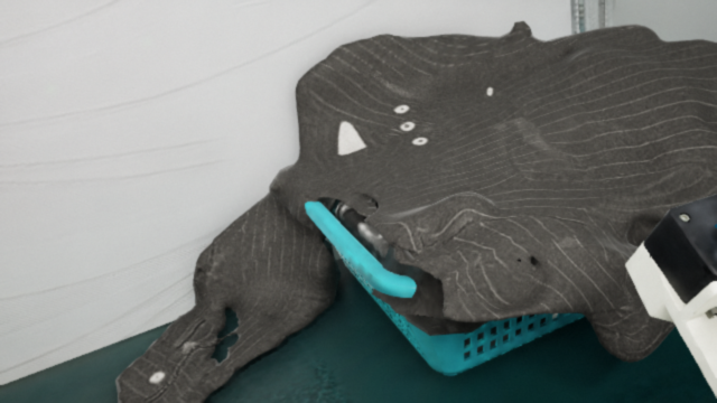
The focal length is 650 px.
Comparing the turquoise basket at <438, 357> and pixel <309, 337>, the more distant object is pixel <309, 337>.
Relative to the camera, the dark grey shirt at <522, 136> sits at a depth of 18.7 inches.
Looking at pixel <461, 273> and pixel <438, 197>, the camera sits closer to pixel <461, 273>.
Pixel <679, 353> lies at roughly 17.4 inches from the camera.
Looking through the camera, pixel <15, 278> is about 21.8 inches away.
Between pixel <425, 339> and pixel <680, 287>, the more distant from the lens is pixel <425, 339>.
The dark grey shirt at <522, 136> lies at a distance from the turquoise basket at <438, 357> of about 6.7 inches.
